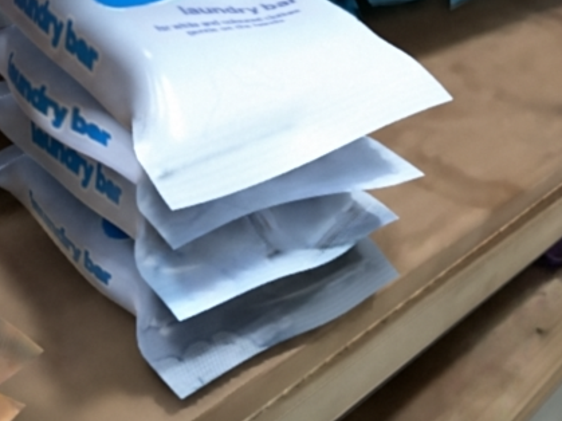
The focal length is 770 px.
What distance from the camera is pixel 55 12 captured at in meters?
0.212

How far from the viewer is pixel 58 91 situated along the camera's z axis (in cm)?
22.6

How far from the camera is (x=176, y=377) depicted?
0.756ft

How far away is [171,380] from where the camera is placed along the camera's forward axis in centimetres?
22.9

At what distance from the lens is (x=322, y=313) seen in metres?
0.258

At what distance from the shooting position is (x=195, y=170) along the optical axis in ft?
0.594

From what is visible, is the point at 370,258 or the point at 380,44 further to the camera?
the point at 370,258

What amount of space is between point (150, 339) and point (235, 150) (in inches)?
3.06

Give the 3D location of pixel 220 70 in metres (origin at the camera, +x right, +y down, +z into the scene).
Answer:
(-0.014, -0.034, 0.197)

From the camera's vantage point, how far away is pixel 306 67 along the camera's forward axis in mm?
209

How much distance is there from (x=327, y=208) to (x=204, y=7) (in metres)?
0.074

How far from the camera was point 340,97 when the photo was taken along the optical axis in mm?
207

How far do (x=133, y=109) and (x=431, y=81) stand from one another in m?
0.083

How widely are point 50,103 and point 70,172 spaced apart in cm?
3.1

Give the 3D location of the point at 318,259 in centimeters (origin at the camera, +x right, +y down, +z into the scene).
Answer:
(1.2, 1.5, 23.7)
